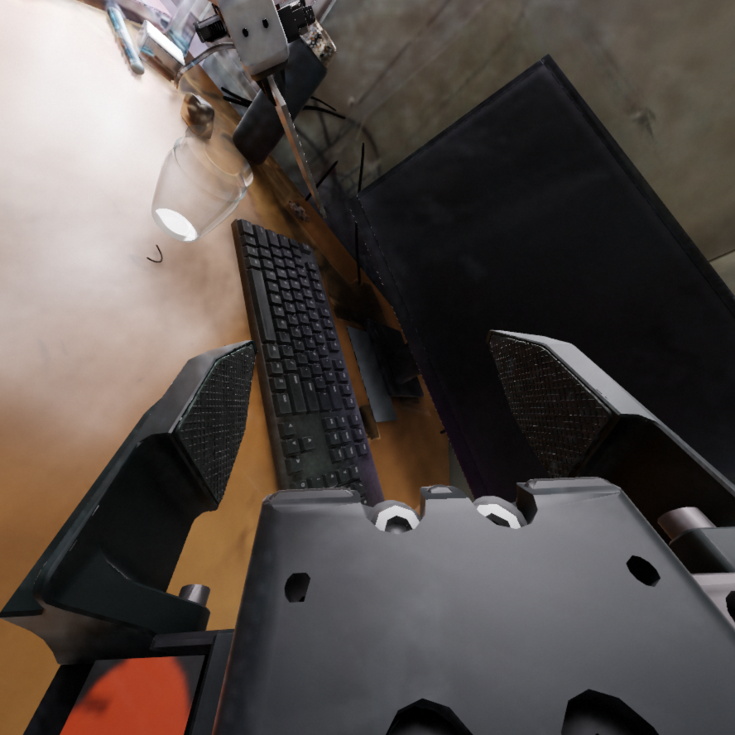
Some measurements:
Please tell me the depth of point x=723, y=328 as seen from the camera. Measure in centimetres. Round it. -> 31 cm.
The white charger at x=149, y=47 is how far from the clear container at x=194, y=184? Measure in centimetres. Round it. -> 34 cm.
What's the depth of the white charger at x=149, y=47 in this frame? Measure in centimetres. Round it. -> 39 cm.
